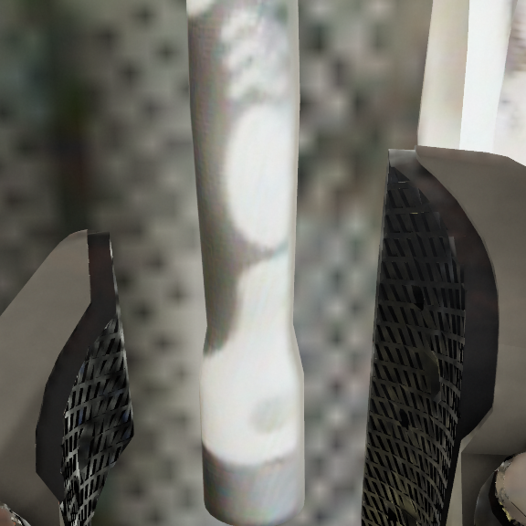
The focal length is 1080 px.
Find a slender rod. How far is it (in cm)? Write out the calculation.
Position in the image: (263, 457)
Opposite edges: (201, 263), (294, 261)
Span in the image = sqrt((294 - 201)**2 + (263 - 261)**2) = 93 px
Actual span ~ 1.2 cm
Depth = focal length * actual span / span in the image = 1080 * 1.2 / 93 = 13.9 cm
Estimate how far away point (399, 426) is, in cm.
11.4
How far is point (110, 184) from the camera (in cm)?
15.3
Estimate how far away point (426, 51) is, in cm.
14.5
